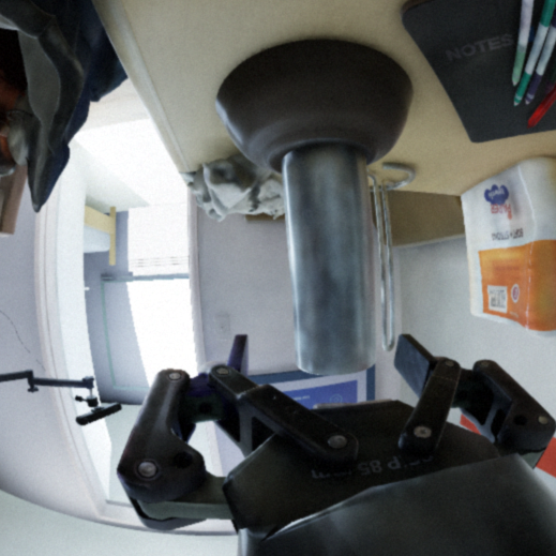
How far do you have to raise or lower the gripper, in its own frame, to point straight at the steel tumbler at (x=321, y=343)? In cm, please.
2.5cm down
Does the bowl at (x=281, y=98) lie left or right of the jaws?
left
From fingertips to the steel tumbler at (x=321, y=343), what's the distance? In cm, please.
approximately 5.4cm
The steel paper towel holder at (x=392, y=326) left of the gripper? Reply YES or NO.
NO
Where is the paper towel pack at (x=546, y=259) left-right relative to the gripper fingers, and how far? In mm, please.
395mm to the right
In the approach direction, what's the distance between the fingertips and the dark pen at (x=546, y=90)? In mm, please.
approximately 7mm
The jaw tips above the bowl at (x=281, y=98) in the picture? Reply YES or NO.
NO
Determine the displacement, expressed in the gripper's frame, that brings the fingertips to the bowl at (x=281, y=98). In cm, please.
2.4cm to the left / 16.2cm up / 4.8cm forward
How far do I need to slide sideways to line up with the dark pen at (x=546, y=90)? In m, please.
0.215m to the right
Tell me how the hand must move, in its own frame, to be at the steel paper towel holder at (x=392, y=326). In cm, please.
18.0cm to the right / 11.7cm down / 28.9cm forward
